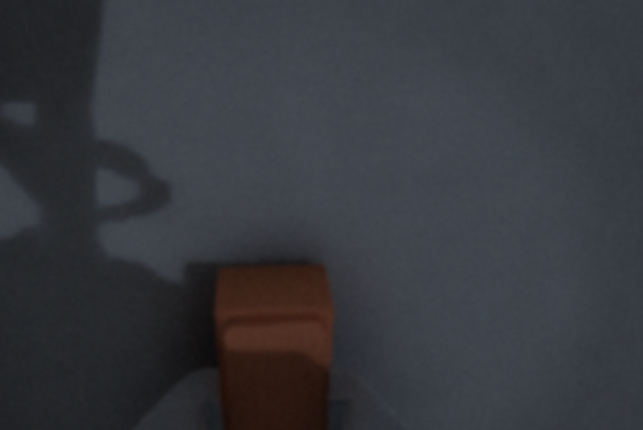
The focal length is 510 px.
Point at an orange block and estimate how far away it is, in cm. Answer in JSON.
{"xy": [276, 333], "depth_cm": 6.7}
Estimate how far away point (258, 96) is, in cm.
6.6
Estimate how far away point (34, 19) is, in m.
0.057
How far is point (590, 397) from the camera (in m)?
0.092
